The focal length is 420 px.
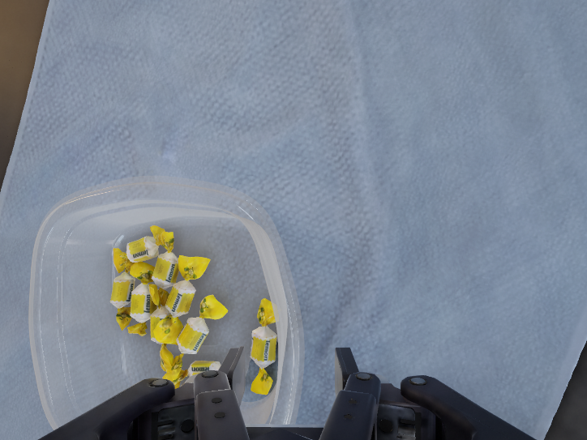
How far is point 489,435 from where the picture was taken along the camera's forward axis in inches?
4.33

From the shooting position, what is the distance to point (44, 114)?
0.32 m

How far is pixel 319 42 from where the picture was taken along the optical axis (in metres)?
0.26

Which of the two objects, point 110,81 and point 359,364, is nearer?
point 359,364

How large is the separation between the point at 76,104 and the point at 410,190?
252 mm

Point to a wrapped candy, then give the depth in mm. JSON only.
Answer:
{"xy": [264, 350], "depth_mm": 260}

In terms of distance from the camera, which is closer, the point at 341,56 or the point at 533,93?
the point at 533,93

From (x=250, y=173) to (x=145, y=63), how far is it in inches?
4.46

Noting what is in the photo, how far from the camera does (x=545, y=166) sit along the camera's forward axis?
0.23 meters

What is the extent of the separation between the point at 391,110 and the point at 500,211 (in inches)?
3.36

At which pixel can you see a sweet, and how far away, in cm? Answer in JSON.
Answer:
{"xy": [141, 248], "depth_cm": 28.2}

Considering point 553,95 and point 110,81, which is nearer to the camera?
point 553,95

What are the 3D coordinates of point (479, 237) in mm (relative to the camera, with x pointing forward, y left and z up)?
(238, -106, -10)

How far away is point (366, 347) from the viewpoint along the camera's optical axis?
0.824 feet

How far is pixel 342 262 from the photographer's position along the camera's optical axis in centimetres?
26.1

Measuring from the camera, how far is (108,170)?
0.30 metres

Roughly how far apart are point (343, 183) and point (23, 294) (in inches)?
10.51

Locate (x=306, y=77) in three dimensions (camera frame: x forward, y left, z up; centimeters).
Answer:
(26.6, -0.9, 9.2)

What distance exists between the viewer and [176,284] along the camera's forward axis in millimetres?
278
